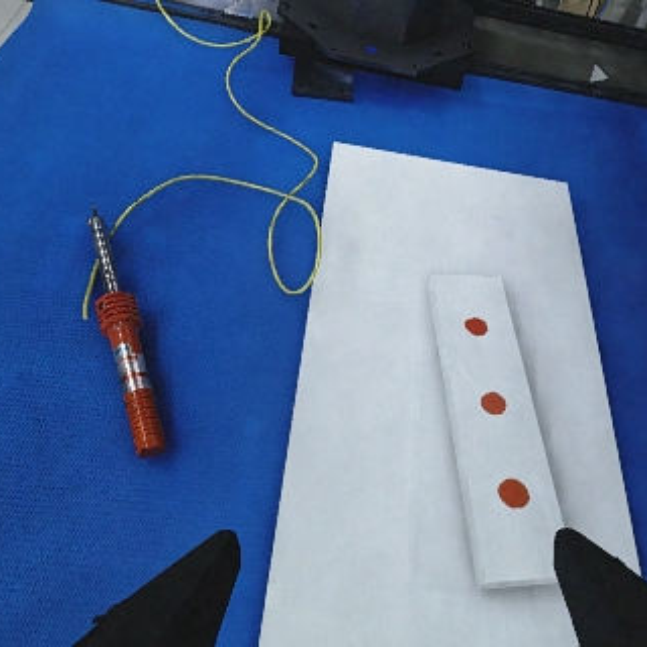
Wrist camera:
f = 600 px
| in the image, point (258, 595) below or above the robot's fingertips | below |
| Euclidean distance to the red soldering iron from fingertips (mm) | 320 |
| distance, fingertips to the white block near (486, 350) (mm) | 300 |
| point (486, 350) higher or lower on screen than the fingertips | higher |
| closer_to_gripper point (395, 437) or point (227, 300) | point (395, 437) |
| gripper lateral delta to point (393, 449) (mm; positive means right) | -7 |
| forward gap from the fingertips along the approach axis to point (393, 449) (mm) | 191 |
